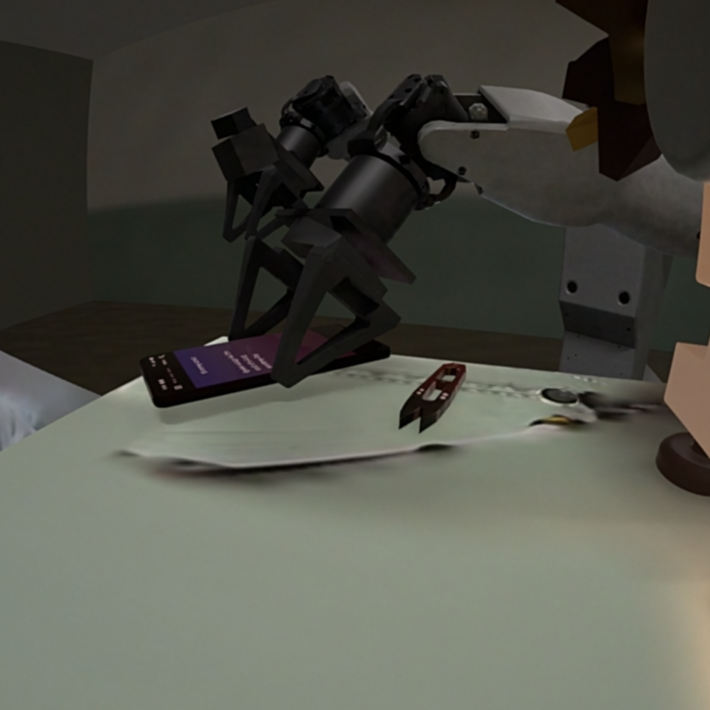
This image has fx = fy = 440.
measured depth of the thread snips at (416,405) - 24 cm.
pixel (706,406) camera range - 14 cm.
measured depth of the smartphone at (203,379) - 24 cm.
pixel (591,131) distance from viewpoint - 18 cm.
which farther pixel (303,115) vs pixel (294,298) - Pixel (303,115).
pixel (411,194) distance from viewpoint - 28 cm.
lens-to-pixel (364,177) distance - 26 cm.
